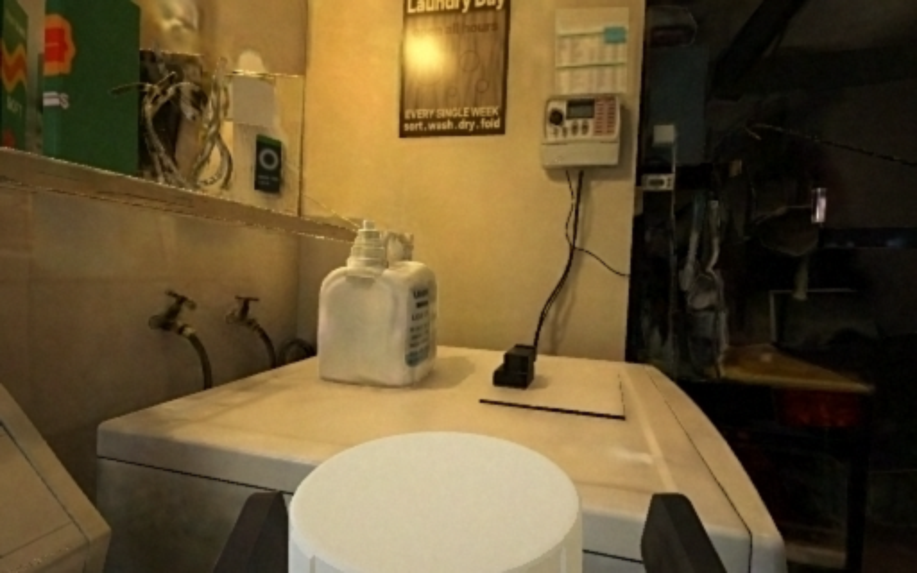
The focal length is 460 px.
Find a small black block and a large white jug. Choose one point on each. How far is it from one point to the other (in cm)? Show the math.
Small black block: at (522, 367), depth ≈ 75.3 cm
Large white jug: at (355, 303), depth ≈ 72.1 cm
Offset across the image ≈ 28.5 cm
Depth offset = 75.3 - 72.1 = 3.2 cm
Total distance = √(offset across the image² + depth offset²) = √(28.5² + 3.2²) = 28.7 cm
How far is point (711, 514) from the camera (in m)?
0.37
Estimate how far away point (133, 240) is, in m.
0.82
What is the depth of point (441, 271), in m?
1.22
